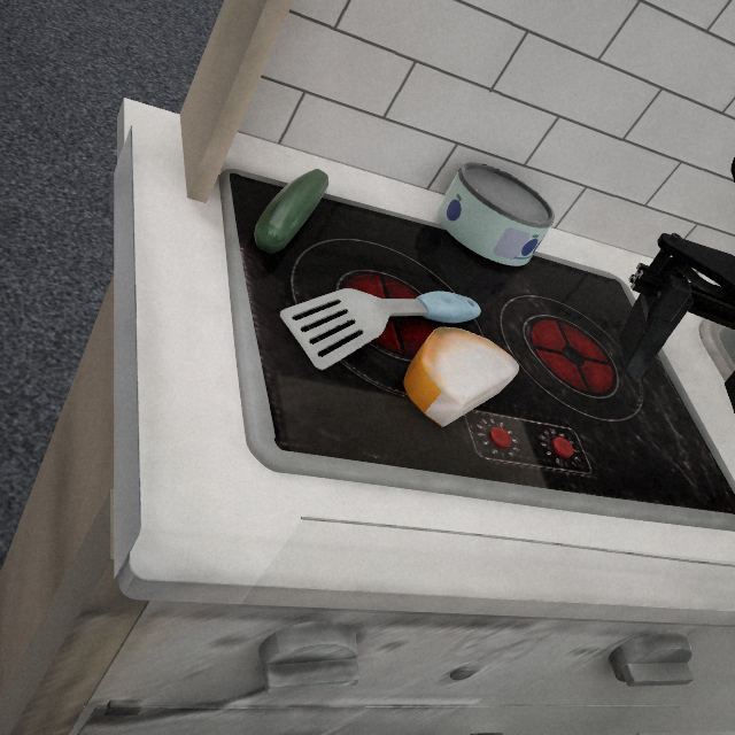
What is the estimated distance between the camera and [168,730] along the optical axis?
1.388 ft

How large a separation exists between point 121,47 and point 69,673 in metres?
1.394

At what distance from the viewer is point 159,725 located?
41.6cm

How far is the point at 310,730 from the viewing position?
1.507 feet

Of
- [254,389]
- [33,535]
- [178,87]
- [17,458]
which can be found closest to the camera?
[254,389]

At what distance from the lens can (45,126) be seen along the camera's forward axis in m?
1.305

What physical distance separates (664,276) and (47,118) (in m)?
1.145

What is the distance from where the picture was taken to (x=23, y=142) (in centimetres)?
125.9

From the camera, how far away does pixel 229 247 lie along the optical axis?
1.394 ft

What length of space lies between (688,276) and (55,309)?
858mm

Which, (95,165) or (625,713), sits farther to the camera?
(95,165)

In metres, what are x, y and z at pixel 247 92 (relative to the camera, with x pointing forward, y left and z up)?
(0.404, 0.054, 0.123)

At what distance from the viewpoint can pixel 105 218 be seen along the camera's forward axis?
123.0 cm

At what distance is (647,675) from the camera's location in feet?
1.474

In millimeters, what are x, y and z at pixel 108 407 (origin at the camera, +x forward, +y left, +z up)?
(508, 146, -22)

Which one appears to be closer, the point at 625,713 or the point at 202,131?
the point at 202,131

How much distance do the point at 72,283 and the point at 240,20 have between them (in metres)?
0.781
